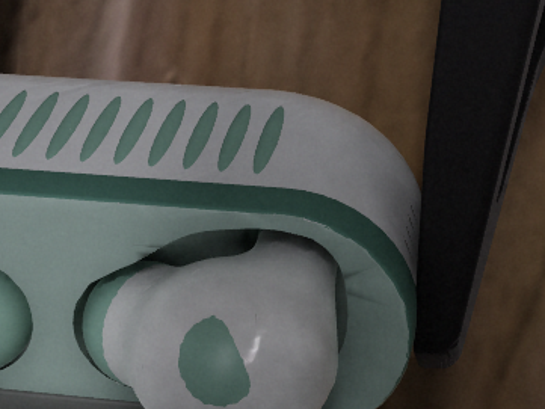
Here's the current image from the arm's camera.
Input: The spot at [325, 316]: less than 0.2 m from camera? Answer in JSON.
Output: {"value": true}
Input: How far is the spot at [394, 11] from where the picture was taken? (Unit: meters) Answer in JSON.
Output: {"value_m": 0.252}
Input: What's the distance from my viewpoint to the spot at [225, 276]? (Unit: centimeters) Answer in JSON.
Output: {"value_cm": 13.0}
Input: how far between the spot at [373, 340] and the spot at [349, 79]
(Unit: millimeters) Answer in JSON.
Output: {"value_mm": 116}
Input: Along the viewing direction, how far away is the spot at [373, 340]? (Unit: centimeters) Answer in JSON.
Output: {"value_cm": 13.5}
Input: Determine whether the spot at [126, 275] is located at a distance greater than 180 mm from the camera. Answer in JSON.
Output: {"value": false}
